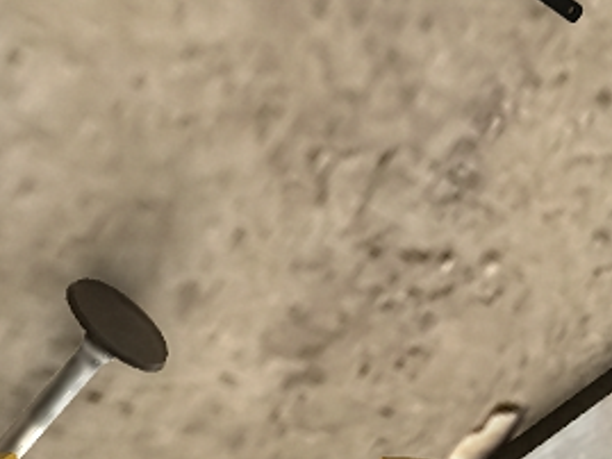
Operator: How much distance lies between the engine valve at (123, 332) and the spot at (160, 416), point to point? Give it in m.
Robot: Roughly 0.059 m.
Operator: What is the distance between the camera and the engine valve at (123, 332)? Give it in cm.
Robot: Approximately 24.8 cm.
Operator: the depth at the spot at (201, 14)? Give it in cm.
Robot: 24.0 cm.
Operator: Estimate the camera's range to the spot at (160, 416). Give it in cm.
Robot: 29.8 cm, roughly.
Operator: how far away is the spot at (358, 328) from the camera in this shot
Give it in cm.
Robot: Maybe 31.8 cm.
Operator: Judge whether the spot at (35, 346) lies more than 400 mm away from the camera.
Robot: no
